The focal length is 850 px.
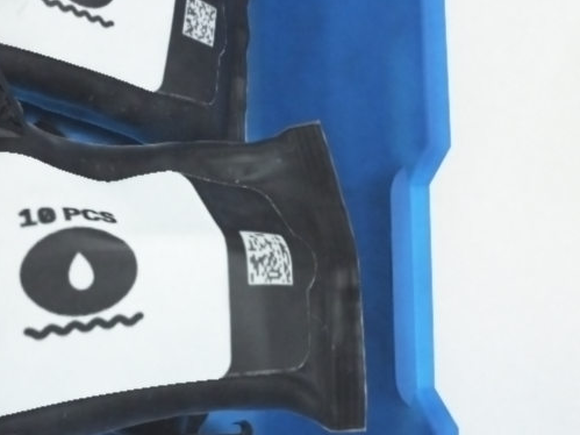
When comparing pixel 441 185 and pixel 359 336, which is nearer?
pixel 359 336

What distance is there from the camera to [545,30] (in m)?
0.432

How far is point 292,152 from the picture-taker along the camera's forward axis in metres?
0.231

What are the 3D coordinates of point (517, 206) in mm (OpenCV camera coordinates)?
(110, -5, 412)

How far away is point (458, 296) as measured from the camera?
0.386m

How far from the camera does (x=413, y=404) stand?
0.903 feet

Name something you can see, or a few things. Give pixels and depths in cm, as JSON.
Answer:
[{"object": "black package", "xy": [58, 248], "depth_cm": 17.5}]

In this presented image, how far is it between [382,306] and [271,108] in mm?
89

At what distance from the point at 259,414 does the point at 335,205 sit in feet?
0.400

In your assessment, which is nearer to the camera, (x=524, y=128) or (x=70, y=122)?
(x=70, y=122)

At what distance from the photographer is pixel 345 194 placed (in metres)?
0.296

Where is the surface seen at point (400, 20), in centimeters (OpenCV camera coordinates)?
(3.7, -6.5, 28.2)

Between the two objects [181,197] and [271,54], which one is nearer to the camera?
[181,197]

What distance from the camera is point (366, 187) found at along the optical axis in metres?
0.291

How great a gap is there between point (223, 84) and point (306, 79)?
3.3 cm

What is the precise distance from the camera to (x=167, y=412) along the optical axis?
0.632ft

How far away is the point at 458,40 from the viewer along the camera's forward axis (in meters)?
0.396

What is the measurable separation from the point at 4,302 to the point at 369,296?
14.4 cm
